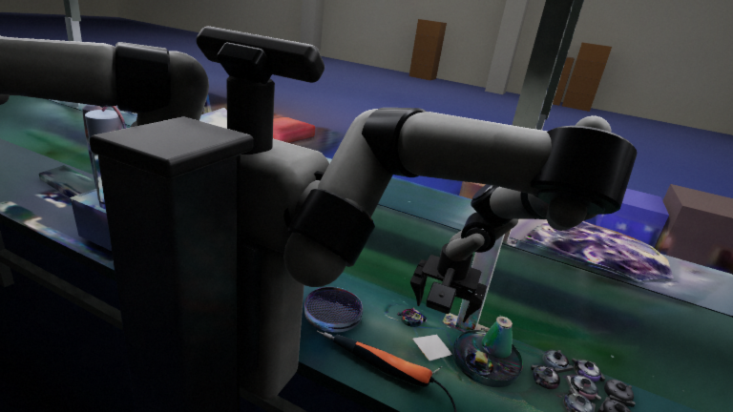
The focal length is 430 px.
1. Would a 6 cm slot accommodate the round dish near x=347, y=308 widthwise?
No.
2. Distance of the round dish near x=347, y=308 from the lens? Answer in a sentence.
I'd estimate 97.0 cm.
